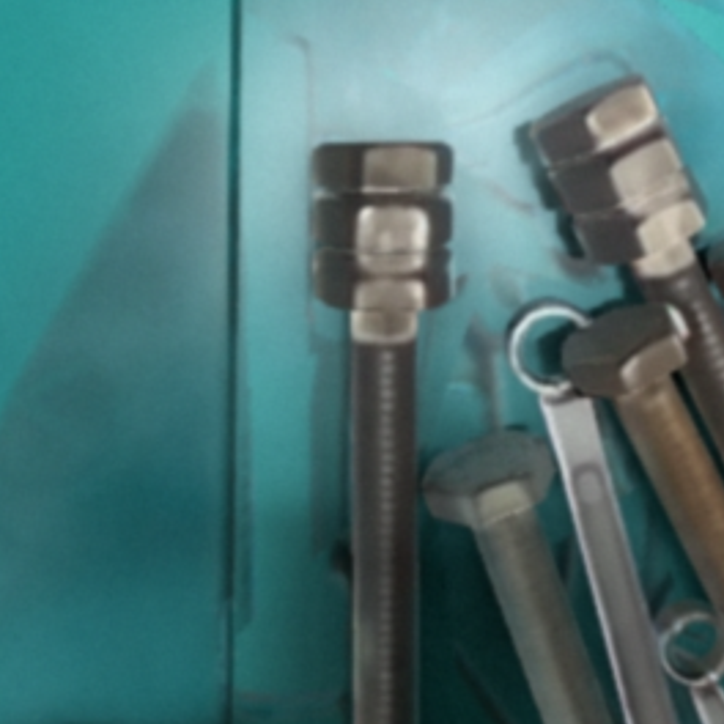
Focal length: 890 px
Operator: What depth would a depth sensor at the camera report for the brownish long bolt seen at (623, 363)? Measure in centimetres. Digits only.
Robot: 12.2
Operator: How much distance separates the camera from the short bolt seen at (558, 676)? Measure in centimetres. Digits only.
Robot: 14.2
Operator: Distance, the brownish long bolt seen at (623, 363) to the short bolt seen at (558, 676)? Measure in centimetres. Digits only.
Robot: 5.0
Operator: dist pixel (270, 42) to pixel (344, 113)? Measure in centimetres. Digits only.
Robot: 1.6
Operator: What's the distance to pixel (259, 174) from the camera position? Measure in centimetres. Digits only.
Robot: 13.4
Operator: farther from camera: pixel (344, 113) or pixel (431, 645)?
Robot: pixel (431, 645)
